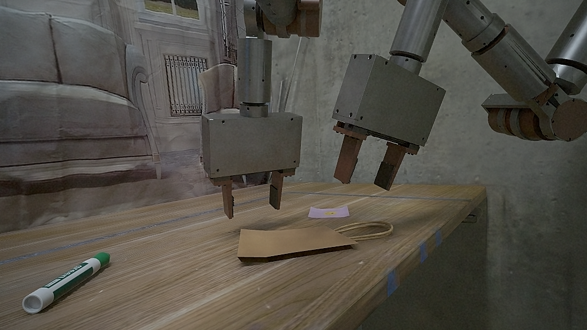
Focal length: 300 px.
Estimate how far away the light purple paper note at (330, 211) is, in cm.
58.5
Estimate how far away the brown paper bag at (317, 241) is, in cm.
40.3
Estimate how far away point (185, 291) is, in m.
0.297
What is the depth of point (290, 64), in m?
1.217
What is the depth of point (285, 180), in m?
1.283
